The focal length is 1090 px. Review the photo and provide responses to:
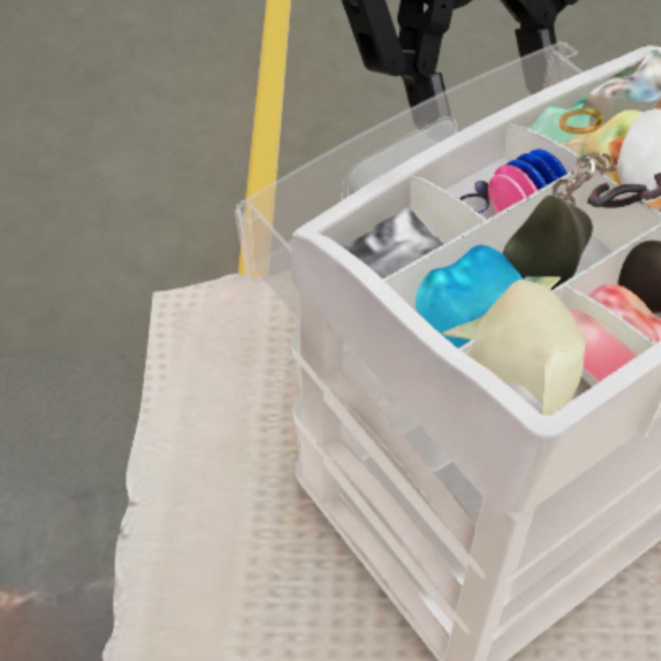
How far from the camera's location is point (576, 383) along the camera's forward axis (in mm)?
413

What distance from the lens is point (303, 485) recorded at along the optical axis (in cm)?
62.0

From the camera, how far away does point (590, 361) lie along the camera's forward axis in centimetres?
42.1

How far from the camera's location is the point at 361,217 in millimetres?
475

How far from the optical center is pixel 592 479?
480 mm

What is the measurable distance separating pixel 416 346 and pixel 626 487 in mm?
135

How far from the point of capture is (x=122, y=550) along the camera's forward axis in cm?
60.4

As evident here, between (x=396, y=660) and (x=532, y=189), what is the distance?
25.5cm

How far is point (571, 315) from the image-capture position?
419 millimetres

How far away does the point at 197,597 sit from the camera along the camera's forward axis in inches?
23.18

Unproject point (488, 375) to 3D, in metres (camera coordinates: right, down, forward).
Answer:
(0.055, 0.016, 0.383)

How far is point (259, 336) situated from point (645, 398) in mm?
329

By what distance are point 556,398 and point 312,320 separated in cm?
12.5

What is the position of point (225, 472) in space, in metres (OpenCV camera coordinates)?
(-0.060, 0.081, 0.632)

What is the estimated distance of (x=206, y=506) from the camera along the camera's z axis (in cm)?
62.0

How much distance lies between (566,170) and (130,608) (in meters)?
0.318

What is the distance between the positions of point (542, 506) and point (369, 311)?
121mm

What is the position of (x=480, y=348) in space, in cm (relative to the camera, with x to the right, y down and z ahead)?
(5.6, 0.6, 40.4)
